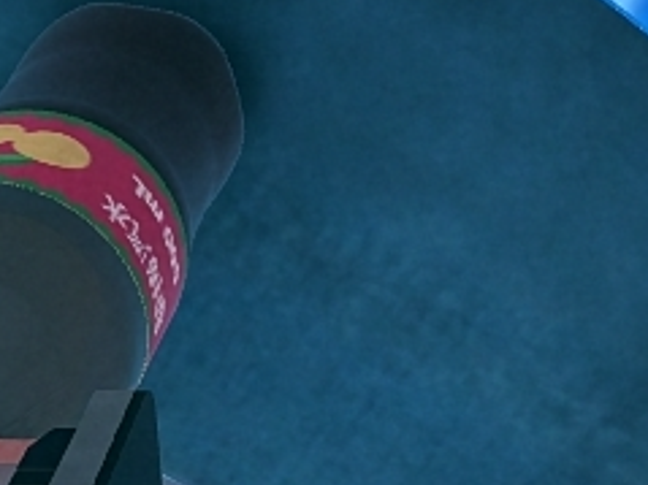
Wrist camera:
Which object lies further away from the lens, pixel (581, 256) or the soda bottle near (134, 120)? pixel (581, 256)
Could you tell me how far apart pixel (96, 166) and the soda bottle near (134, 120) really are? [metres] ~0.037 meters
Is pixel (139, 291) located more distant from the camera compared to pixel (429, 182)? no
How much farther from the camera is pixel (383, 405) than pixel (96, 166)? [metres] ~0.166 meters
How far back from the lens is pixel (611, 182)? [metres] ~0.486 meters
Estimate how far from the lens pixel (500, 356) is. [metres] ~0.510 meters
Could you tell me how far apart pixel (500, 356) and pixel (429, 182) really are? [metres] ~0.060 meters
